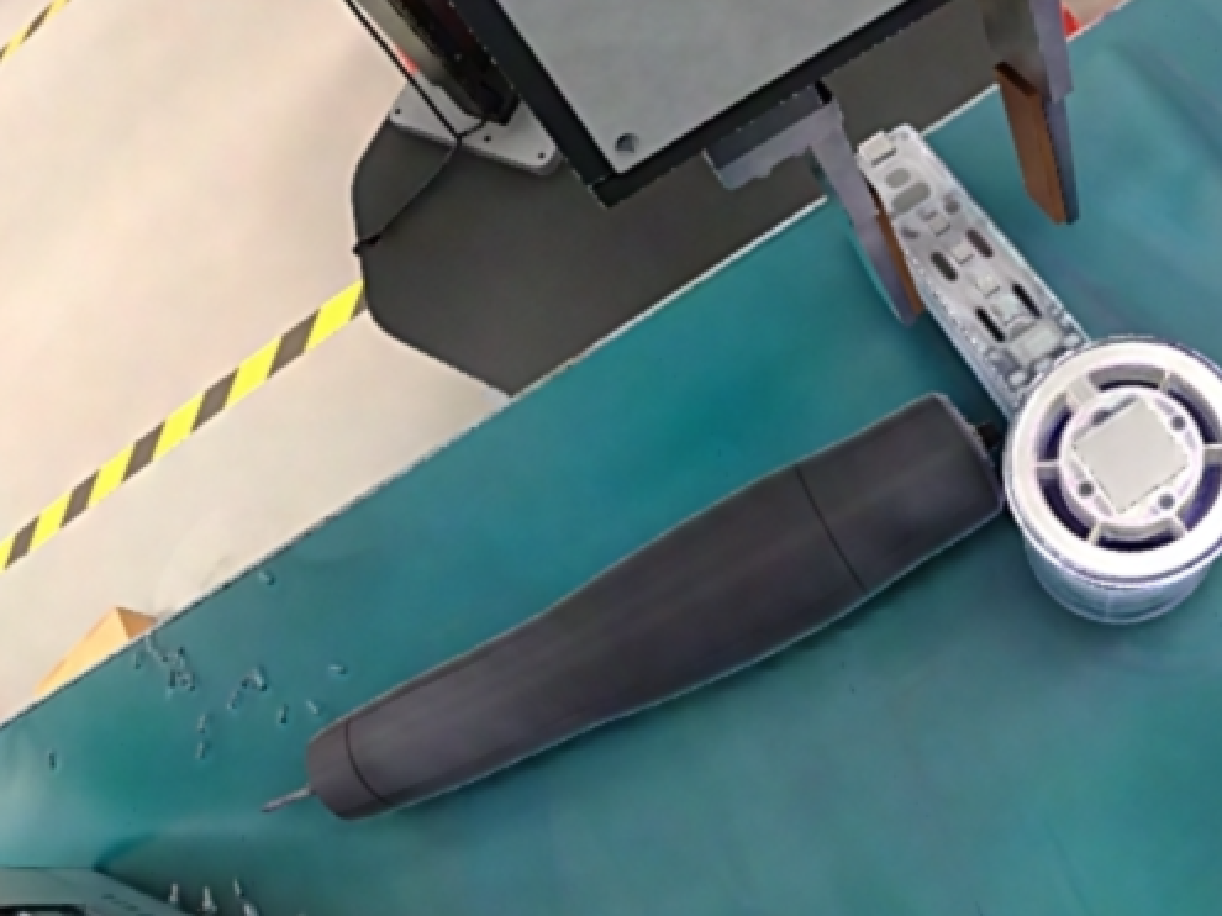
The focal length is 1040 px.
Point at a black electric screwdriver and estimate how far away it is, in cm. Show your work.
Pixel: (559, 657)
Endpoints: (601, 573), (672, 698)
Apparent size = √((672 − 601)² + (698 − 573)²) = 144 px
Physical size ≈ 3.8 cm
Depth = focal length × physical size ÷ apparent size = 1040 × 3.8 ÷ 144 = 27.4 cm
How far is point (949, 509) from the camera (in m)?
0.233
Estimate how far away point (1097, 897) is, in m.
0.212
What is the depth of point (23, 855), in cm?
33.9
